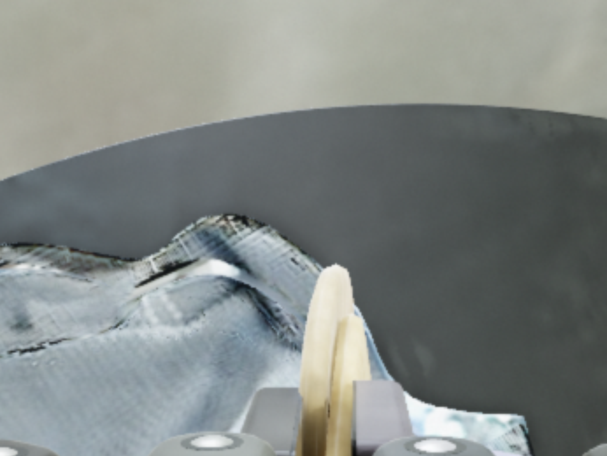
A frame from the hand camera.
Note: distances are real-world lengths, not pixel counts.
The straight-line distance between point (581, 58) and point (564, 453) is 93 centimetres.
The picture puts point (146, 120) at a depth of 98 centimetres.
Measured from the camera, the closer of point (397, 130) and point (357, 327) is point (357, 327).
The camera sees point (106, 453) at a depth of 43 centimetres.
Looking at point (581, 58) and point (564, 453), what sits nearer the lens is point (564, 453).
